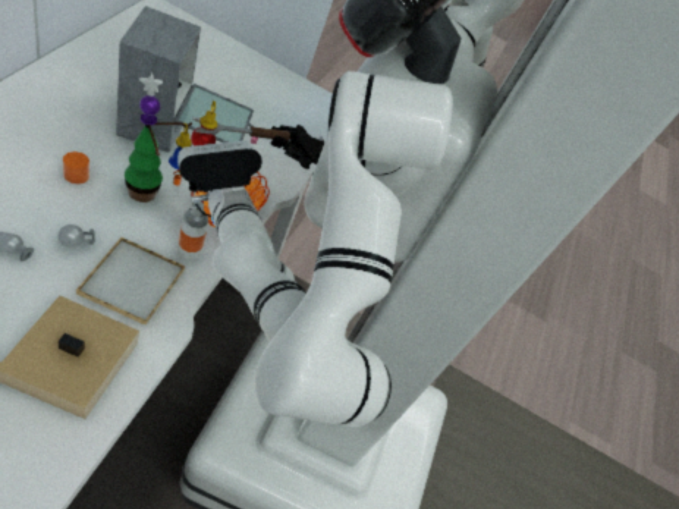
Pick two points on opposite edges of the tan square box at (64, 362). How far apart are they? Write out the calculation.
True size ≈ 15.0 cm
Edge pixels: (46, 403), (89, 308)
Size in pixels = √((89 - 46)² + (403 - 308)²) = 104 px
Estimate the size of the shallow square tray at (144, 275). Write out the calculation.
True size ≈ 12.3 cm
Edge pixels: (97, 264), (165, 296)
Size in pixels = √((165 - 97)² + (296 - 264)²) = 75 px
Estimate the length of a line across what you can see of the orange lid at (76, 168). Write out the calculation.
True size ≈ 5.9 cm
Edge pixels: (76, 151), (76, 184)
Size in pixels = 184 - 151 = 33 px
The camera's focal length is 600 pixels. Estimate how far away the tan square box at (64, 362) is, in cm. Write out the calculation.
Depth = focal length · true size / size in pixels = 600 · 15.0 / 104 = 86.5 cm
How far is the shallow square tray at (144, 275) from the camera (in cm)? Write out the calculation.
Depth = focal length · true size / size in pixels = 600 · 12.3 / 75 = 98.4 cm
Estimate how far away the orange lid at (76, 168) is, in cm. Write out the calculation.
Depth = focal length · true size / size in pixels = 600 · 5.9 / 33 = 107.3 cm
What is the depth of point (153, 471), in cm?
154.3
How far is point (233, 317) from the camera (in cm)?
189.9
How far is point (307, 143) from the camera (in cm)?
105.8
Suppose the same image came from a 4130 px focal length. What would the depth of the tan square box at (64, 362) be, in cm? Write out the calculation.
Depth = focal length · true size / size in pixels = 4130 · 15.0 / 104 = 595.7 cm
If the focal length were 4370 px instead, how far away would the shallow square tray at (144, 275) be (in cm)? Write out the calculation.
Depth = focal length · true size / size in pixels = 4370 · 12.3 / 75 = 716.7 cm
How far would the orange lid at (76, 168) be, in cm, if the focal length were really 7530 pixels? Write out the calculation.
Depth = focal length · true size / size in pixels = 7530 · 5.9 / 33 = 1346.3 cm
